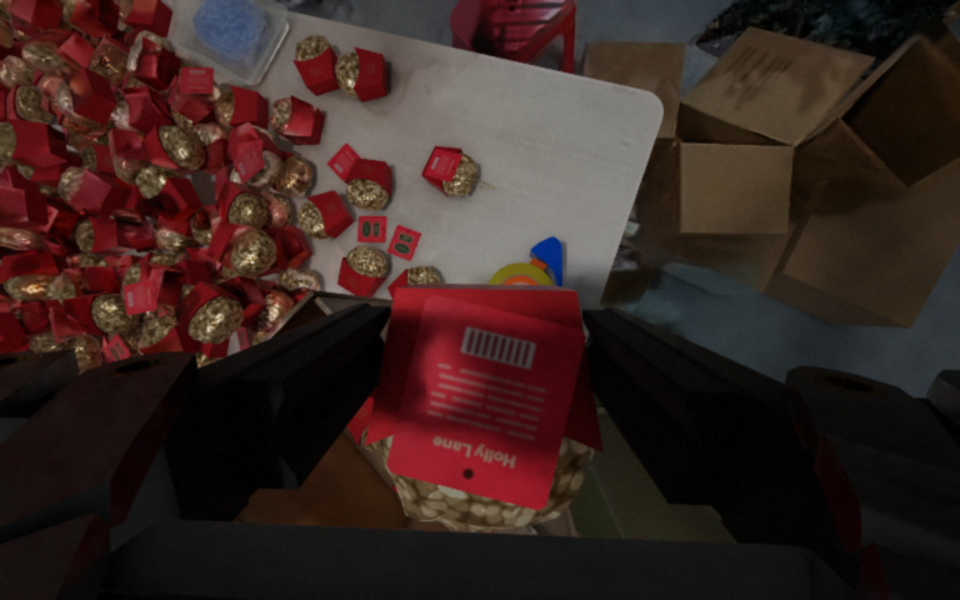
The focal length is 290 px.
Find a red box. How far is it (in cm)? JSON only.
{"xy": [208, 308], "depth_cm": 41.6}
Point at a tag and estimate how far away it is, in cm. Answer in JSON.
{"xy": [401, 235], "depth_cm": 53.7}
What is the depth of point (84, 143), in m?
0.589
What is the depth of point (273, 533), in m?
0.022
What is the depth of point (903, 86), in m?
0.761
